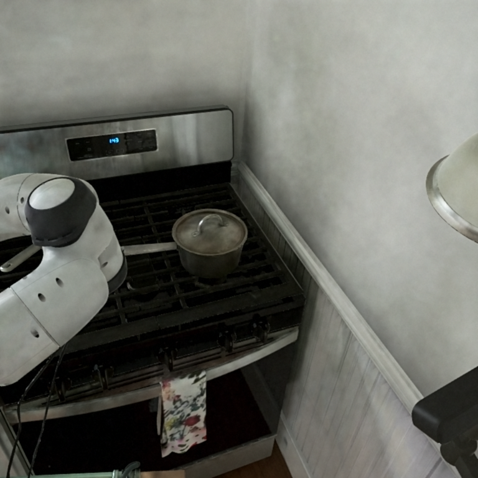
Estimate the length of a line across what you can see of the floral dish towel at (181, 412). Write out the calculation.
Actual span ~ 13.1 cm
Opposite edges: (157, 412), (205, 412)
Span in the image = 205 - 157 = 48 px
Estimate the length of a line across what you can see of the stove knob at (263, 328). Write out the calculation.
Actual span ~ 5.0 cm
Opposite edges: (256, 337), (268, 323)
Span in the image = sqrt((268 - 256)**2 + (337 - 323)**2) = 18 px
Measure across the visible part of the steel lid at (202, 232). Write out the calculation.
Actual span ~ 19.3 cm
Opposite edges: (171, 232), (247, 232)
Span in the image = 247 - 171 = 76 px
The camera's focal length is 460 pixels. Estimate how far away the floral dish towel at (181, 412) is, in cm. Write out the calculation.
Depth = focal length * actual span / span in the image = 460 * 13.1 / 48 = 125.5 cm
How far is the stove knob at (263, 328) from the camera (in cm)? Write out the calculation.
Depth = focal length * actual span / span in the image = 460 * 5.0 / 18 = 127.8 cm
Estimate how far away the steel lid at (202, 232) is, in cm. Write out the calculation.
Depth = focal length * actual span / span in the image = 460 * 19.3 / 76 = 116.8 cm
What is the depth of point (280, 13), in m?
1.260
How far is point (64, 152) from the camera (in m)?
1.316
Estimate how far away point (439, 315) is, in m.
0.874
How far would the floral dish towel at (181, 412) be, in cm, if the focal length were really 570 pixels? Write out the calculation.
Depth = focal length * actual span / span in the image = 570 * 13.1 / 48 = 155.6 cm
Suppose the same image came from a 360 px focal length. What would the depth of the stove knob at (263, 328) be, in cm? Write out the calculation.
Depth = focal length * actual span / span in the image = 360 * 5.0 / 18 = 100.0 cm
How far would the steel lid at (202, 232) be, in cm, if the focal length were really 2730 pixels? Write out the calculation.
Depth = focal length * actual span / span in the image = 2730 * 19.3 / 76 = 693.3 cm
